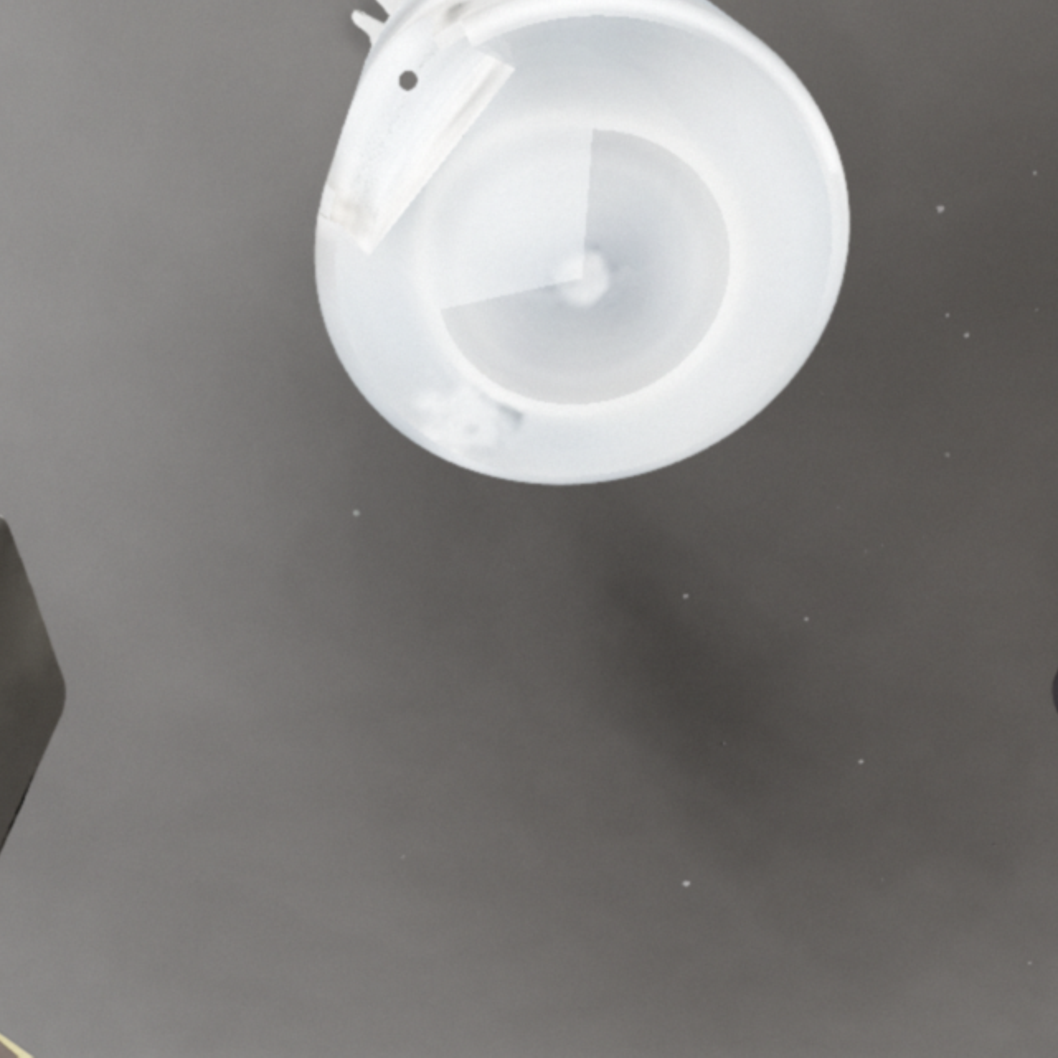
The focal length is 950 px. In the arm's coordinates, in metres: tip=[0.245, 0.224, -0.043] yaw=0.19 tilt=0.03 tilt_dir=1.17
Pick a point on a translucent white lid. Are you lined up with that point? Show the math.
Translucent white lid: at (581, 202)
Where the gripper would land: (533, 373)
Error right in the image: about 0.005 m
Error up in the image: about 0.020 m
Image right, in the arm's axes = (cos(yaw), sin(yaw)) = (cos(0.19), sin(0.19)) = (0.982, 0.189)
Image up, in the arm's axes = (-sin(yaw), cos(yaw)) = (-0.189, 0.982)
Move = error right * image right + error up * image up = 0.005 * (0.982, 0.189) + 0.020 * (-0.189, 0.982) = (0.001, 0.021) m
Target = tip + move = (0.245, 0.224) + (0.001, 0.021) = (0.246, 0.245) m
Length of the move = sqrt(0.001^2 + 0.021^2) = 0.021 m
Lined up (within 0.02 m)? 0.021 >= 0.02, so no
